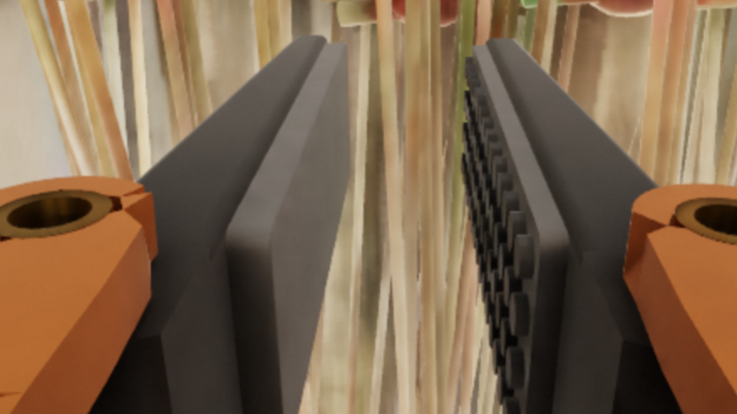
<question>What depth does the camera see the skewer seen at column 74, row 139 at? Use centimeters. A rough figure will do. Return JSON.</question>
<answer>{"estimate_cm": 13}</answer>
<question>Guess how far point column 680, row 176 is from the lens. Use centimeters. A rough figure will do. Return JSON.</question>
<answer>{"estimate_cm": 18}</answer>
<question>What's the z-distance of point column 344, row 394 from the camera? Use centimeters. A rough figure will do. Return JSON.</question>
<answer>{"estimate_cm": 22}</answer>
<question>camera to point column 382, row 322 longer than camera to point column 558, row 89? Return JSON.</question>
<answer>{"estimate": true}</answer>
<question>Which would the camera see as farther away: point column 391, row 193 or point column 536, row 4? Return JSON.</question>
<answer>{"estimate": "point column 536, row 4"}</answer>
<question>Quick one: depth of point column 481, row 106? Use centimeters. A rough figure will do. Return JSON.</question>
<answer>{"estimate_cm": 8}</answer>
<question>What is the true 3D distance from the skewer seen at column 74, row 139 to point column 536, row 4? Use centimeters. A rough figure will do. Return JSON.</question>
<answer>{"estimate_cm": 10}</answer>
